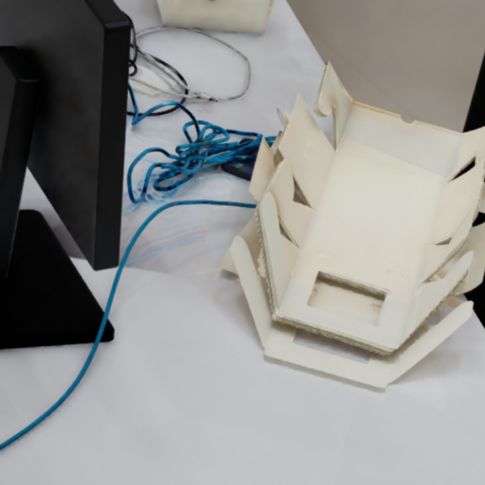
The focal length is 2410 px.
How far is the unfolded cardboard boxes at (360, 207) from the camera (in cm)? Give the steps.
Real size ~ 20.8 cm
Edge pixels: (271, 182), (464, 238)
Size in the image = sqrt((464 - 271)**2 + (238 - 182)**2) = 201 px
Depth = focal length * real size / size in the image = 2410 * 20.8 / 201 = 249.4 cm
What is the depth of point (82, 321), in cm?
228.9
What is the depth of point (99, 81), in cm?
204.2
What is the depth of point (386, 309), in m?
2.438
